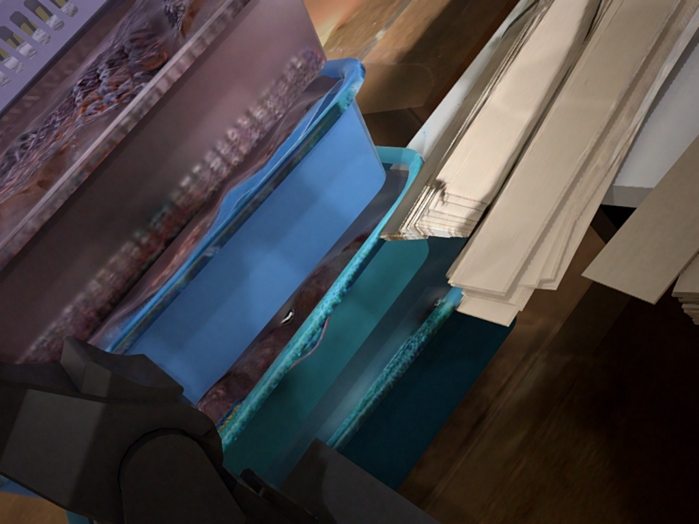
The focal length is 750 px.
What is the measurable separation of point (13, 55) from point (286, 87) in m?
0.19

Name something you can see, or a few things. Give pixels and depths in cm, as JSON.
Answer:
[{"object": "fanned card strips", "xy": [540, 181], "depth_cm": 42.9}, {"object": "long beige strip", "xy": [664, 216], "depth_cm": 33.7}]

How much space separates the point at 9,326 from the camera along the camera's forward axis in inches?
19.18

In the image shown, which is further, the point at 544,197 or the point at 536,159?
the point at 536,159

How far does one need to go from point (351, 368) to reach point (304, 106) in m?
0.25

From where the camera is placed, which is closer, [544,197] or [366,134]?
[544,197]

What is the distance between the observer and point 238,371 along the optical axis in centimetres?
56.2

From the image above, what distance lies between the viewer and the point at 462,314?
2.162ft

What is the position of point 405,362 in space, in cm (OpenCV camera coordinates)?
(4.5, 8.2, 61.4)

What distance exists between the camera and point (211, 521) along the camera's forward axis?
0.32 metres

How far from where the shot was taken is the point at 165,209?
0.52 m

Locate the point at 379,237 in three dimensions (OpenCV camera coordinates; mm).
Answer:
(23, -18, 571)

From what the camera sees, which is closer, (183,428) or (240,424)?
(183,428)

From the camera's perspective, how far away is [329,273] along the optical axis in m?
0.58

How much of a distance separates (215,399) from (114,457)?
24.8cm

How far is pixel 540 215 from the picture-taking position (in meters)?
0.41

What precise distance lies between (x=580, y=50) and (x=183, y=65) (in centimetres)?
25.9

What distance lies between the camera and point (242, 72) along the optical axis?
517 millimetres
